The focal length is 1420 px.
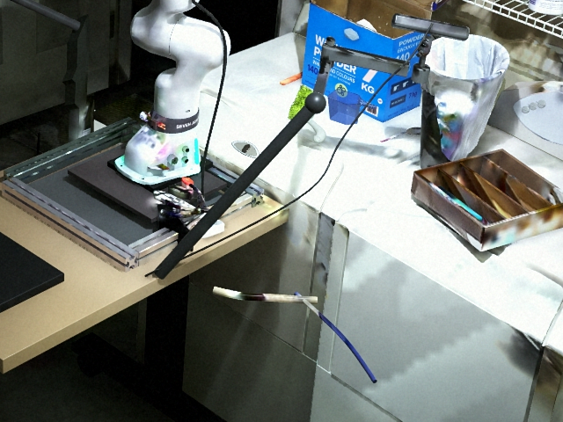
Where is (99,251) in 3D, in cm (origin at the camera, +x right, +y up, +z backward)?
(-41.9, -9.2, -327.5)

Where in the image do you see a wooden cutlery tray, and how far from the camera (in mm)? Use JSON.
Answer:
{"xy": [520, 213], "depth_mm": 3258}

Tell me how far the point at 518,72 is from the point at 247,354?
1133 millimetres

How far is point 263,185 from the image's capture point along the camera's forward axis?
3.572 metres

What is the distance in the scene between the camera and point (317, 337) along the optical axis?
11.928 ft

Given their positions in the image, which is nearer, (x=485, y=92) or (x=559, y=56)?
(x=485, y=92)

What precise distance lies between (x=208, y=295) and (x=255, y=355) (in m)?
0.213

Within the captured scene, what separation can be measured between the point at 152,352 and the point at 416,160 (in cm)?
93.4

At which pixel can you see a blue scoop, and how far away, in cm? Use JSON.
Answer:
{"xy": [347, 101], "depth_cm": 368.5}

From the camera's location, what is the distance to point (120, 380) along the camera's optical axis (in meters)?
4.034

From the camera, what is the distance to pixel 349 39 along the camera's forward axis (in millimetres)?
3658

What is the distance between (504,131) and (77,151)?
3.623 ft

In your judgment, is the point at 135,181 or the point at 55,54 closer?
the point at 135,181

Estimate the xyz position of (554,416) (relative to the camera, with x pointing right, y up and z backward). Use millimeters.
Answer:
(605, -455, -3137)

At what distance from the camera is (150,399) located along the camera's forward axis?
13.006 ft

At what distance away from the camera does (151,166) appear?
347.2cm

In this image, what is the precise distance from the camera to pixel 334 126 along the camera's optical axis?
11.962 feet

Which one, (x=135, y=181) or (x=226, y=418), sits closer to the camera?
(x=135, y=181)

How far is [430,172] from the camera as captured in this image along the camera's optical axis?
338.0 cm
